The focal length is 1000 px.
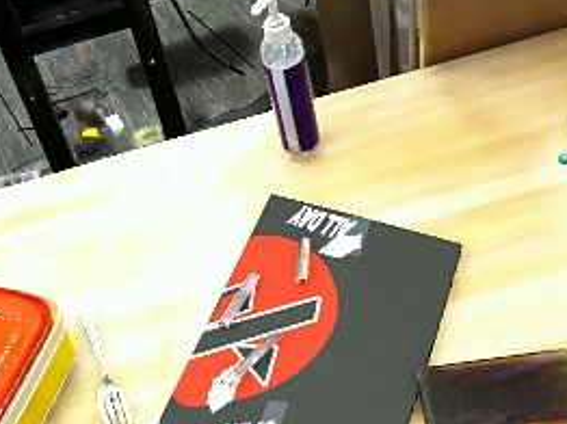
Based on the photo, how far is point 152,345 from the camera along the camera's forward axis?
99.6 centimetres

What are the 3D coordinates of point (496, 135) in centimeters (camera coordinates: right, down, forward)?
(22.8, -8.4, 111.5)

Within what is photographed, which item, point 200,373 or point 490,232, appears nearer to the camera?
point 200,373

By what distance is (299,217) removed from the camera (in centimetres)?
107.3

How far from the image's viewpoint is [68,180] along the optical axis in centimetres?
118.1

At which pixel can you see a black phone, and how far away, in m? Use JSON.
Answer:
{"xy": [533, 388], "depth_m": 0.888}

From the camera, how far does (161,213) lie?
111.9cm

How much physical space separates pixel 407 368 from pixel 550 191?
258mm

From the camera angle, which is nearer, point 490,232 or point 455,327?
point 455,327

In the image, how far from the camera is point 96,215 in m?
1.134

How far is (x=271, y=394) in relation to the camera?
0.929m

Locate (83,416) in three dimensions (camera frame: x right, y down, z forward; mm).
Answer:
(-194, 198, 951)

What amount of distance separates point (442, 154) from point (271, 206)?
19.3 cm

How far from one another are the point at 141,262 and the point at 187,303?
0.271 feet

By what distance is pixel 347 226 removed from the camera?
1.053m

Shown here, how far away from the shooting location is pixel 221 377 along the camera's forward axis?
3.121 ft

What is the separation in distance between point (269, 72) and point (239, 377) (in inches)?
12.78
